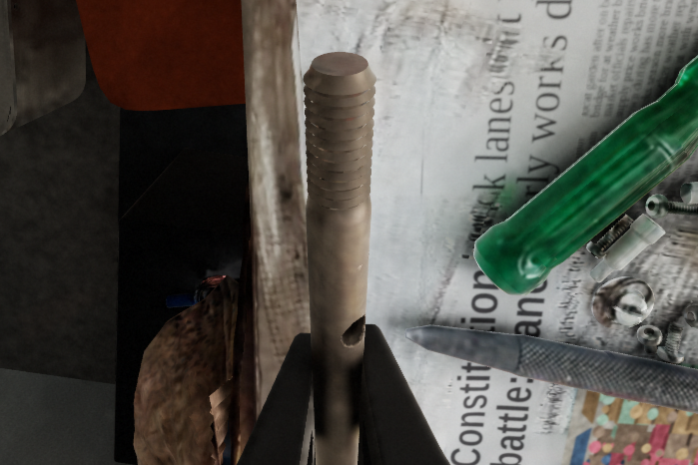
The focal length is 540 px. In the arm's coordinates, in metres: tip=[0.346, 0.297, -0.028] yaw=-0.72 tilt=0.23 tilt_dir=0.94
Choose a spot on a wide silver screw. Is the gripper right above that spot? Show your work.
Wide silver screw: at (633, 297)
Going straight down, the gripper lands at: (339, 211)
Offset right in the image ≈ 0.087 m
Offset up in the image ≈ -0.025 m
Image right, in the arm's axes = (cos(yaw), sin(yaw)) = (cos(-0.72), sin(-0.72)) = (0.752, -0.659)
Image up, in the arm's axes = (-sin(yaw), cos(yaw)) = (0.659, 0.752)
Move = offset right × image right + offset up × image up = 0.087 × (0.752, -0.659) + (-0.025) × (0.659, 0.752) = (0.049, -0.076) m
Goal = tip + move = (0.346, 0.297) + (0.049, -0.076) = (0.395, 0.221) m
Distance to move = √(0.049² + (-0.076)²) = 0.090 m
Lined up (within 0.02 m)? 0.090 ≥ 0.02, so no
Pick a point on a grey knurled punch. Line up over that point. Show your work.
Grey knurled punch: at (602, 379)
Going straight down, the gripper lands at: (339, 211)
Offset right in the image ≈ 0.078 m
Offset up in the image ≈ -0.048 m
Image right, in the arm's axes = (cos(yaw), sin(yaw)) = (cos(-0.72), sin(-0.72)) = (0.752, -0.659)
Image up, in the arm's axes = (-sin(yaw), cos(yaw)) = (0.659, 0.752)
Move = offset right × image right + offset up × image up = 0.078 × (0.752, -0.659) + (-0.048) × (0.659, 0.752) = (0.027, -0.087) m
Goal = tip + move = (0.346, 0.297) + (0.027, -0.087) = (0.373, 0.210) m
Distance to move = √(0.027² + (-0.087)²) = 0.091 m
Already lined up (within 0.02 m)? 0.091 ≥ 0.02, so no
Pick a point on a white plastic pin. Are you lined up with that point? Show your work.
White plastic pin: at (639, 238)
Going straight down, the gripper lands at: (339, 211)
Offset right in the image ≈ 0.083 m
Offset up in the image ≈ -0.004 m
Image right, in the arm's axes = (cos(yaw), sin(yaw)) = (cos(-0.72), sin(-0.72)) = (0.752, -0.659)
Image up, in the arm's axes = (-sin(yaw), cos(yaw)) = (0.659, 0.752)
Move = offset right × image right + offset up × image up = 0.083 × (0.752, -0.659) + (-0.004) × (0.659, 0.752) = (0.060, -0.058) m
Goal = tip + move = (0.346, 0.297) + (0.060, -0.058) = (0.406, 0.239) m
Distance to move = √(0.060² + (-0.058)²) = 0.083 m
Lined up (within 0.02 m)? 0.083 ≥ 0.02, so no
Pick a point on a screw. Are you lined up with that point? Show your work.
Screw: at (597, 248)
Going straight down, the gripper lands at: (339, 211)
Offset right in the image ≈ 0.074 m
Offset up in the image ≈ -0.008 m
Image right, in the arm's axes = (cos(yaw), sin(yaw)) = (cos(-0.72), sin(-0.72)) = (0.752, -0.659)
Image up, in the arm's axes = (-sin(yaw), cos(yaw)) = (0.659, 0.752)
Move = offset right × image right + offset up × image up = 0.074 × (0.752, -0.659) + (-0.008) × (0.659, 0.752) = (0.050, -0.055) m
Goal = tip + move = (0.346, 0.297) + (0.050, -0.055) = (0.396, 0.242) m
Distance to move = √(0.050² + (-0.055)²) = 0.074 m
Lined up (within 0.02 m)? 0.074 ≥ 0.02, so no
